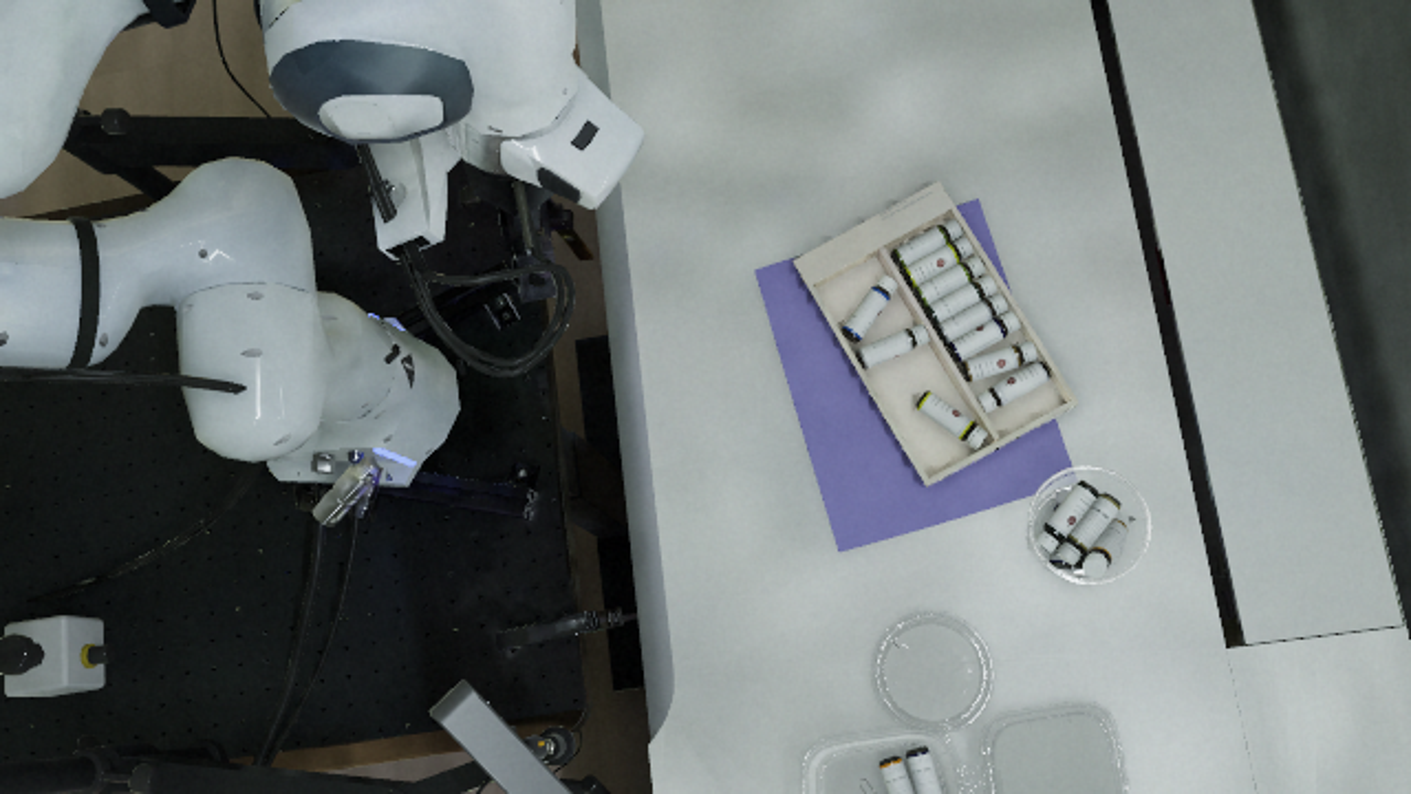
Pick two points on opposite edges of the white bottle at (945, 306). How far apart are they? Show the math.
Actual size: about 6.8 cm
Edges: (926, 317), (982, 287)
Size in the image = sqrt((982 - 926)^2 + (317 - 287)^2) = 64 px
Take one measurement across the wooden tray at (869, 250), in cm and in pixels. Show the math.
Actual size: about 28.1 cm
Edges: (868, 220), (1002, 445)
Size in the image = sqrt((1002 - 868)^2 + (445 - 220)^2) = 262 px
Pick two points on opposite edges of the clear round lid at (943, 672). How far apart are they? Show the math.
Actual size: about 12.3 cm
Edges: (871, 672), (994, 672)
Size in the image = 994 - 871 = 123 px
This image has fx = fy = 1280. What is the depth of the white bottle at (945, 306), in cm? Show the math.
Depth = focal length * actual size / size in the image = 1280 * 6.8 / 64 = 136.0 cm
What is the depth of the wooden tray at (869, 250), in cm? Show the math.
Depth = focal length * actual size / size in the image = 1280 * 28.1 / 262 = 137.3 cm
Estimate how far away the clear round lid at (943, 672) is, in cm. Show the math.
Depth = focal length * actual size / size in the image = 1280 * 12.3 / 123 = 128.0 cm
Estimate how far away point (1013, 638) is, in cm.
130.4
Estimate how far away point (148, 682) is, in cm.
137.8
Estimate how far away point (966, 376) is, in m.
1.34
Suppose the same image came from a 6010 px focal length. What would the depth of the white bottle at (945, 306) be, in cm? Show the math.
Depth = focal length * actual size / size in the image = 6010 * 6.8 / 64 = 638.6 cm
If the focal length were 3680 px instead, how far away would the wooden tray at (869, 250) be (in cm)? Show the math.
Depth = focal length * actual size / size in the image = 3680 * 28.1 / 262 = 394.7 cm
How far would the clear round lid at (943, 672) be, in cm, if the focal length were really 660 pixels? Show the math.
Depth = focal length * actual size / size in the image = 660 * 12.3 / 123 = 66.0 cm
